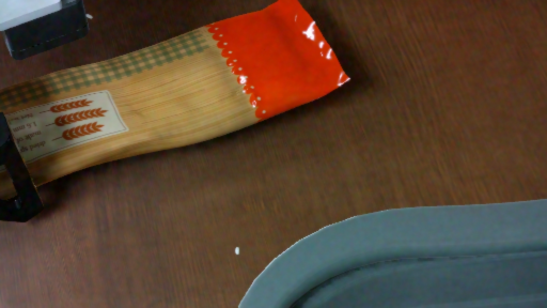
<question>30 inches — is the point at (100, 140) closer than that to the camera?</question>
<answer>no</answer>
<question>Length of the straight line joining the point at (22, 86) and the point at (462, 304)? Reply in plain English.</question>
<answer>~18.8 inches</answer>
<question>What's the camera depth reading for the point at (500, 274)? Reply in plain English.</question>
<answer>Its depth is about 25.9 inches.</answer>
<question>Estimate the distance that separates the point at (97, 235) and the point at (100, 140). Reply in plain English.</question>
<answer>Straight line: 2.0 inches.</answer>
